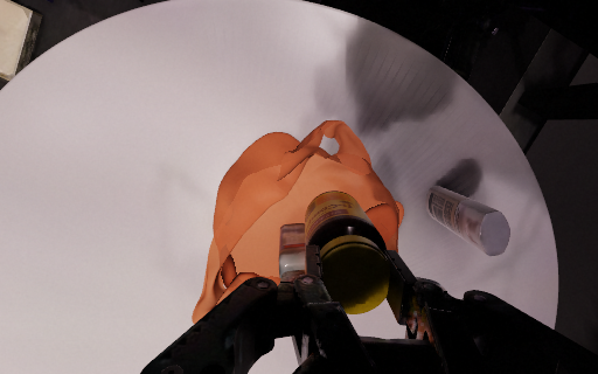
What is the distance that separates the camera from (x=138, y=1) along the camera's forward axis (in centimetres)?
126.2

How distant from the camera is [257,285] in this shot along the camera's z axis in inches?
4.58

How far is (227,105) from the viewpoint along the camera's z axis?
0.37 m

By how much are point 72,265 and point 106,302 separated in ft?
0.22

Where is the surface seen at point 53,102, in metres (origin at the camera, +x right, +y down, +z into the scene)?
(-0.302, -0.104, 0.364)

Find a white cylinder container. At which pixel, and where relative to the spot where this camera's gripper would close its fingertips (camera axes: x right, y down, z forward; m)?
(437,209), offset (0.142, -0.016, 0.195)

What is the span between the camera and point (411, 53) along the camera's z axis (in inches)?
14.15

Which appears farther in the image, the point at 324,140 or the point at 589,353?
the point at 324,140

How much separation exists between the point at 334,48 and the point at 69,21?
1.47 m

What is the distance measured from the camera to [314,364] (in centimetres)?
8.2

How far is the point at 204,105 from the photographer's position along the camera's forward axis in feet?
1.21

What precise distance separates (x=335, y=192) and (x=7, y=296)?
0.49 m

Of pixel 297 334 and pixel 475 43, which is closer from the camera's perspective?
pixel 297 334

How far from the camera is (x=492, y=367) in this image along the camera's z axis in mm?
110

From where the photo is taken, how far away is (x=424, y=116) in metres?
0.38

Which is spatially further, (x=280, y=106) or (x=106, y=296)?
(x=106, y=296)

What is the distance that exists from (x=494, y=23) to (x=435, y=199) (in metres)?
0.25

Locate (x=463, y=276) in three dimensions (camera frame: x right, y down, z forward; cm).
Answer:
(23.4, 12.7, 42.2)
